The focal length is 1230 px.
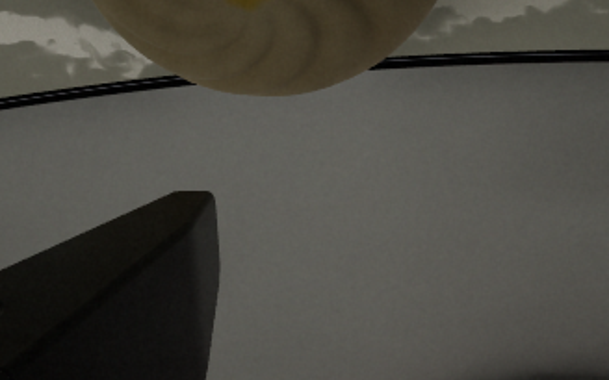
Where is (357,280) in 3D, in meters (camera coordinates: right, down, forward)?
(0.013, 0.022, 0.296)

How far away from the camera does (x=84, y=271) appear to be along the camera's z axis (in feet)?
0.304

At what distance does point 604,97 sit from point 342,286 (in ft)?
0.274

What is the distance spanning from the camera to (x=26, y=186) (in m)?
0.275

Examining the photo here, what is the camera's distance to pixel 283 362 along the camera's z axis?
1.056ft

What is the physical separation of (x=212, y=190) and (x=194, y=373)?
0.162 metres

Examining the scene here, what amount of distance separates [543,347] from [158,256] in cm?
22.9

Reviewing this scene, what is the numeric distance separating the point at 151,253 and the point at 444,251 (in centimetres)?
19.4

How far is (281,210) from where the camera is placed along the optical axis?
0.278 m

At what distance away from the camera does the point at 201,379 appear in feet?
0.380

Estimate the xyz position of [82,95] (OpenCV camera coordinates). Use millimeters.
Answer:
(-41, -18, 231)

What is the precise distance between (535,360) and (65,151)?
133 mm

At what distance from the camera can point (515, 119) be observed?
0.833ft

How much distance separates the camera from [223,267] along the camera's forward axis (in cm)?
29.4

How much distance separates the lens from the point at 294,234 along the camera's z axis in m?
0.284

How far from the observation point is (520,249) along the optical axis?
0.285m

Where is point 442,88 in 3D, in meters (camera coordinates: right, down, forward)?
(0.028, -0.021, 0.248)

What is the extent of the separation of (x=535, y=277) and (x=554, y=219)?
0.069 feet
